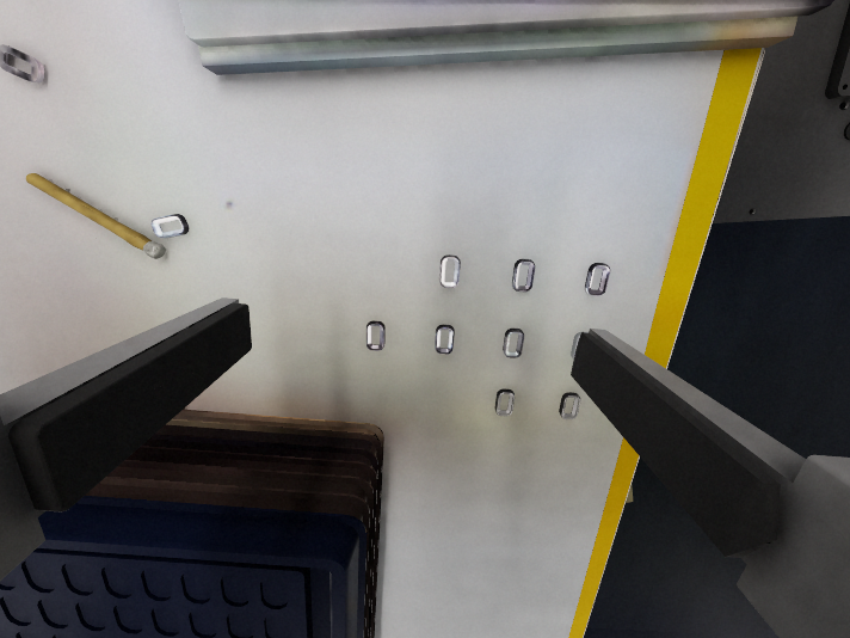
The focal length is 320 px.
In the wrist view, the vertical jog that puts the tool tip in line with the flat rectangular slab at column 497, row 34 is 9.2 cm up.
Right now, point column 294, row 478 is 10.9 cm from the gripper tips.
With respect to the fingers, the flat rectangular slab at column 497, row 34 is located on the right.
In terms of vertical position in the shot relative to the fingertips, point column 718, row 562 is further down.
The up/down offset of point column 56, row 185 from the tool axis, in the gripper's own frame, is 4.0 cm up.
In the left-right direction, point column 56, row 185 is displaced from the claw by 16.0 cm to the left.
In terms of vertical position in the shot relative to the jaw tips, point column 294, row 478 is further down.
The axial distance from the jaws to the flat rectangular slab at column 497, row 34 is 6.6 cm.
